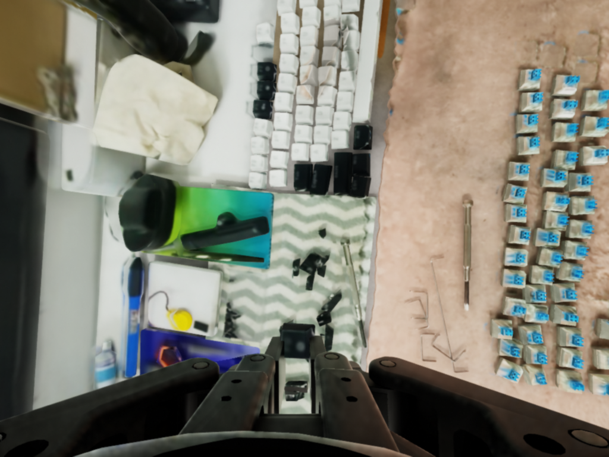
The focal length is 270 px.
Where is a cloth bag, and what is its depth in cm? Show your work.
Position in the image: (154, 106)
Endpoints: (141, 155), (168, 68)
Size in the image = √((168 - 141)² + (155 - 68)²) = 91 px
Physical size ≈ 7.7 cm
Distance = focal length · physical size / size in the image = 270 · 7.7 / 91 = 22.8 cm
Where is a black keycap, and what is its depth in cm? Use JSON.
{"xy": [292, 335], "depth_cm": 13.2}
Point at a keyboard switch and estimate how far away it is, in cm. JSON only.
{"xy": [521, 122], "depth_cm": 21.8}
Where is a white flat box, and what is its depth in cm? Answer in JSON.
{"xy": [198, 293], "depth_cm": 26.7}
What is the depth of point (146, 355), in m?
0.28
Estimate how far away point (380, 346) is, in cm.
24.7
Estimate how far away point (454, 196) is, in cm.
23.6
